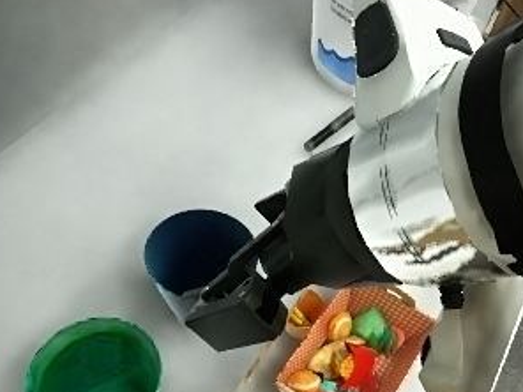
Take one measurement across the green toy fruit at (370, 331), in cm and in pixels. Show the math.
Real size ≈ 9.0 cm
Opposite edges: (360, 316), (387, 358)
Size in the image = √((387 - 360)² + (358 - 316)²) = 50 px
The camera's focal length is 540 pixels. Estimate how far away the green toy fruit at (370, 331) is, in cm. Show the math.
Distance = focal length · real size / size in the image = 540 · 9.0 / 50 = 97.2 cm
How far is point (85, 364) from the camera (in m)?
0.38
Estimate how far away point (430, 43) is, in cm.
21.4
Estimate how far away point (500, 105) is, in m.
0.17
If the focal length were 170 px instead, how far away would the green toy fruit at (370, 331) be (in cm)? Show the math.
Distance = focal length · real size / size in the image = 170 · 9.0 / 50 = 30.6 cm
